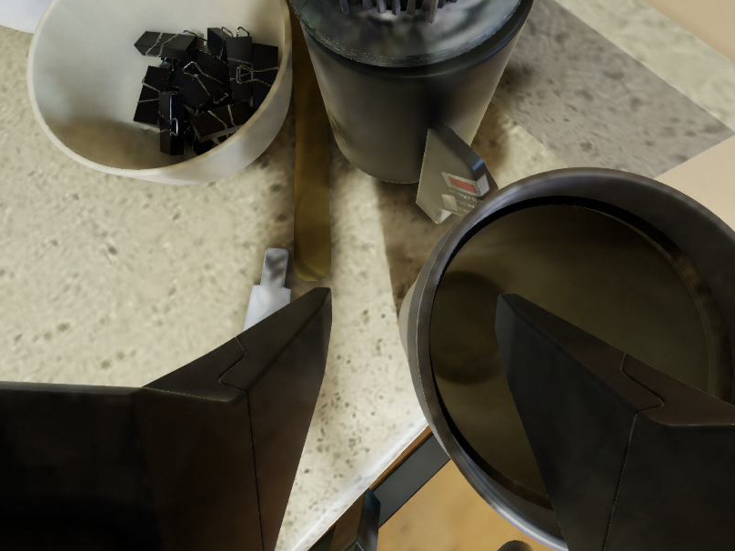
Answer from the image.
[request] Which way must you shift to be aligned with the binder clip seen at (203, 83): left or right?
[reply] left
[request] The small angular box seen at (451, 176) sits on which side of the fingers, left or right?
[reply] right
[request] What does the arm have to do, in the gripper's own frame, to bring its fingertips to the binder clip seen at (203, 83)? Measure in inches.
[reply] left 5.5 in, up 2.1 in, forward 8.2 in
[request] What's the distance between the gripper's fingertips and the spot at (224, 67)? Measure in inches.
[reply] about 10.3 in
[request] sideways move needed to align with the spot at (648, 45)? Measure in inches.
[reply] right 4.3 in
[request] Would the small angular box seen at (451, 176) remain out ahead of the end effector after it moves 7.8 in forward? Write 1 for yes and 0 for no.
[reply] 0
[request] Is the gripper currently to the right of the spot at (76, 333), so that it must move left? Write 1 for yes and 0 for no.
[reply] 1
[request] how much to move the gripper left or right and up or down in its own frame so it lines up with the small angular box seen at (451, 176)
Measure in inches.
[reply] right 0.9 in, up 0.5 in
